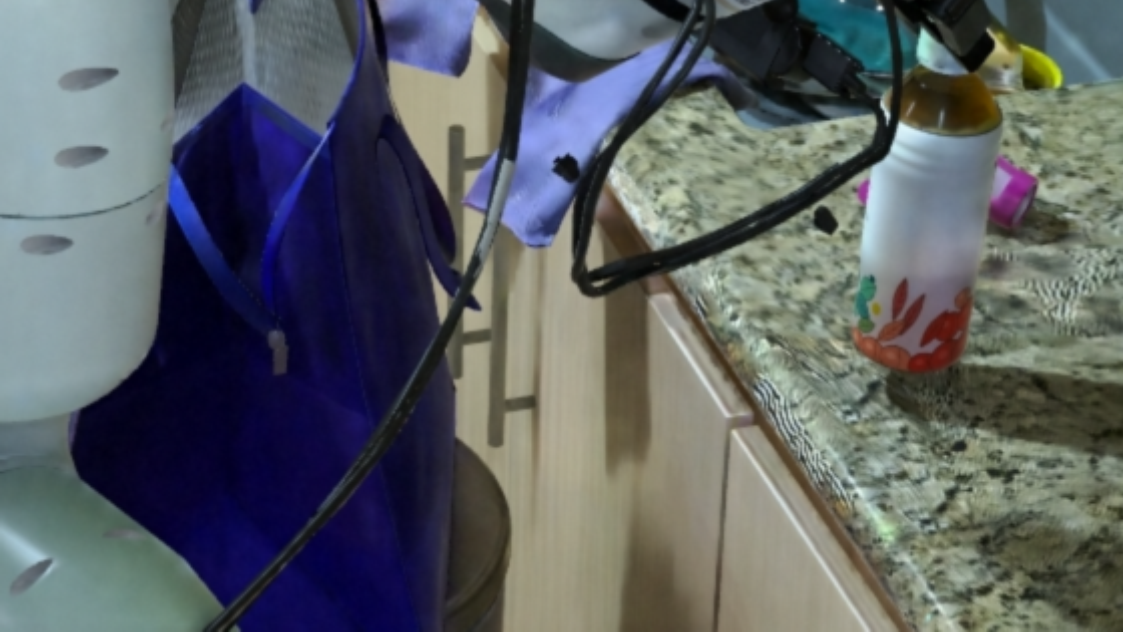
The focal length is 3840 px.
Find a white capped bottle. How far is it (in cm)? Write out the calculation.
Location: (909, 255)
Edges: (866, 209), (986, 229)
Apparent size = √((986 − 866)² + (229 − 209)²) = 122 px
Physical size ≈ 6.5 cm
Distance = focal length × physical size / apparent size = 3840 × 6.5 / 122 = 204.6 cm
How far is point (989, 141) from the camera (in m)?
2.039
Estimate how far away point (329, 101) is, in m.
2.317
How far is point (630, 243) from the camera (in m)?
2.472
